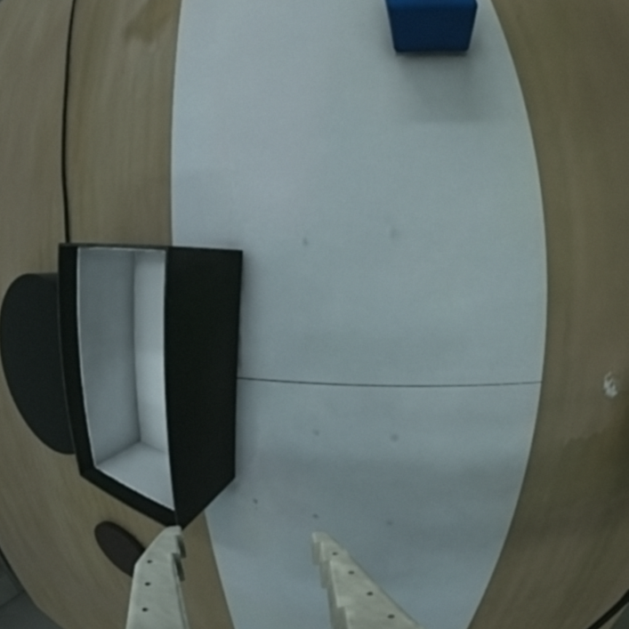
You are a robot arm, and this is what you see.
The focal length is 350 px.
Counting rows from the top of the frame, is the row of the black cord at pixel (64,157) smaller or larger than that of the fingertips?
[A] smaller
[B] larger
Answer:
[A]
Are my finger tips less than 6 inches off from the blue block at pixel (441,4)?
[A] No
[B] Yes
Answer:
[A]
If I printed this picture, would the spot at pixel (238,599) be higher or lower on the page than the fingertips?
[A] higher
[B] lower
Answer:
[B]
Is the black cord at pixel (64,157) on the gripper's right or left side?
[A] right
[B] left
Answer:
[B]
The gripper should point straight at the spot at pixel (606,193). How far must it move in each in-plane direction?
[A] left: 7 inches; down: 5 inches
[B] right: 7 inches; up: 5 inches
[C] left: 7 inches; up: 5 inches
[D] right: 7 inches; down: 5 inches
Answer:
[B]
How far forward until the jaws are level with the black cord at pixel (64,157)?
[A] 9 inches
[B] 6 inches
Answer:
[B]
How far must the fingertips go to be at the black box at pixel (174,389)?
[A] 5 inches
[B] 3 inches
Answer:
[B]
